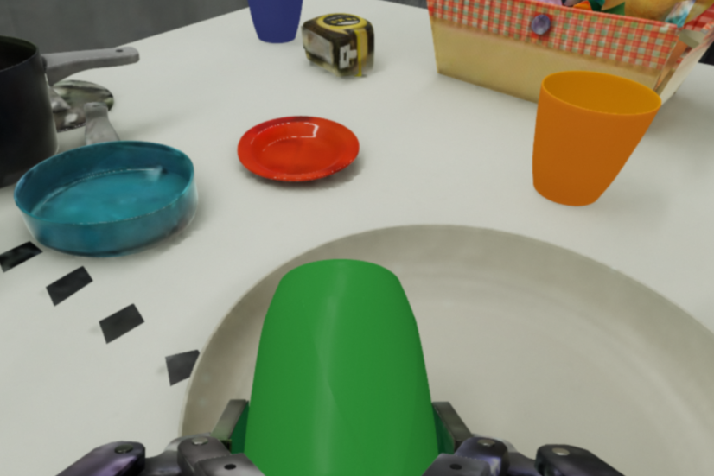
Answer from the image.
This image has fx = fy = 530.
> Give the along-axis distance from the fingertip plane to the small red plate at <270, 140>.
I'd say 10.5 inches.
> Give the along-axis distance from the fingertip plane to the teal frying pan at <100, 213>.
I'd say 7.0 inches.
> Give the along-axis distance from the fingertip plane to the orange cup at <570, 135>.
I'd say 6.6 inches.
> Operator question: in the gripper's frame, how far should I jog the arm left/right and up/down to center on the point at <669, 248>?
It's 9.0 inches right and 2.4 inches up.
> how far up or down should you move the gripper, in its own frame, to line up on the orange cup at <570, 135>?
Shift 5.4 inches up.
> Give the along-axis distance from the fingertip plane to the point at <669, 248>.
I'd say 6.7 inches.
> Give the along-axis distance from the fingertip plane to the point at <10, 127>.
I'd say 7.3 inches.
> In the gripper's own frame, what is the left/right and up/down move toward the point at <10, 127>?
Go 9.1 inches left and 5.8 inches up.
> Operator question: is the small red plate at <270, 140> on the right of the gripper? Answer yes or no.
no
